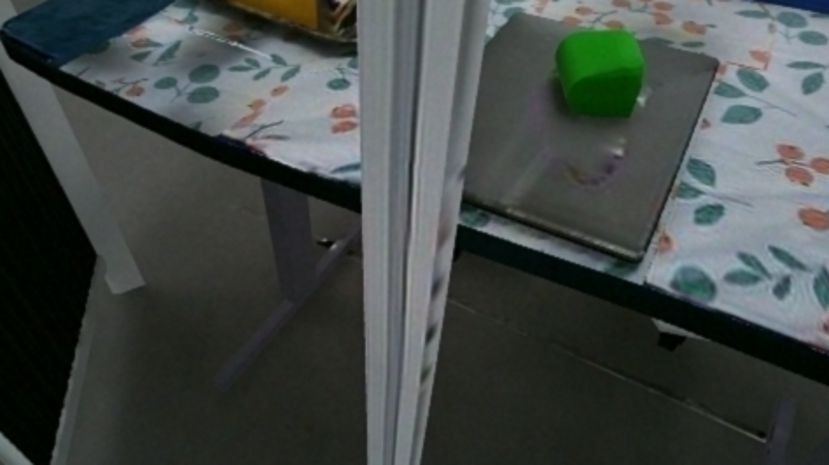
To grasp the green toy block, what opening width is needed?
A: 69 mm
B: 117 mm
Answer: A: 69 mm
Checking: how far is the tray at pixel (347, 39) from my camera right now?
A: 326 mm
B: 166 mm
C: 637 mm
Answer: C: 637 mm
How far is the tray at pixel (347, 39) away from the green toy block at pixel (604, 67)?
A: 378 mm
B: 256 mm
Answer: B: 256 mm
